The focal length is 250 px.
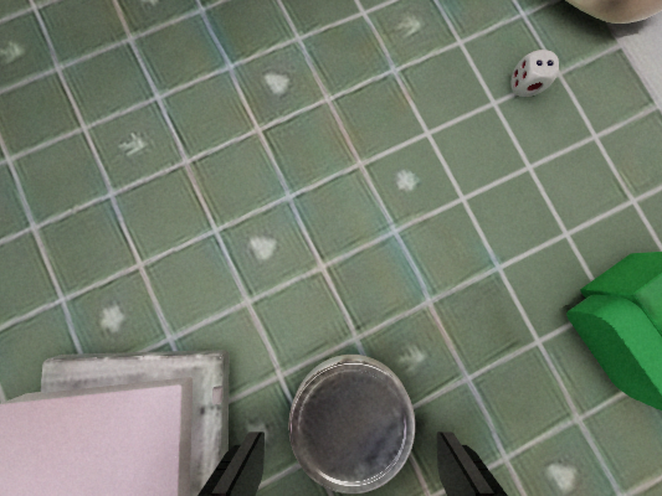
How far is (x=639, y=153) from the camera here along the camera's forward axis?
0.147m

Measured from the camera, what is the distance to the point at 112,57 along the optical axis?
0.173 meters

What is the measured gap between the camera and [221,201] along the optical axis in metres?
0.159

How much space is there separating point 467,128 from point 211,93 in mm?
167

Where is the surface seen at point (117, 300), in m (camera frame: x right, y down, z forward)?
(-0.126, 0.032, 0.157)

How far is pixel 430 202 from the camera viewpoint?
0.499ft

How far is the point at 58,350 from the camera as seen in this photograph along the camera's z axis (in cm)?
15.6

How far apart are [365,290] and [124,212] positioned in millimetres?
156

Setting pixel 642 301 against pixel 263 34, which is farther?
pixel 263 34

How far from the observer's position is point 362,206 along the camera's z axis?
15.4 cm

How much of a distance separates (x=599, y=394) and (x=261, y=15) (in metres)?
0.318

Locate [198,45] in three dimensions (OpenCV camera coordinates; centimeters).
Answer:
(-8.6, -13.4, 17.0)

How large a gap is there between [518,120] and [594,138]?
50 millimetres

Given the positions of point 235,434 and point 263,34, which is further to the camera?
point 263,34

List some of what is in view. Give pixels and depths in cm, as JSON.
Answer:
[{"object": "small white die", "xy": [523, 82], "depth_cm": 14.4}]

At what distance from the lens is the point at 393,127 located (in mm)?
158

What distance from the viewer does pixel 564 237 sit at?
0.477 feet
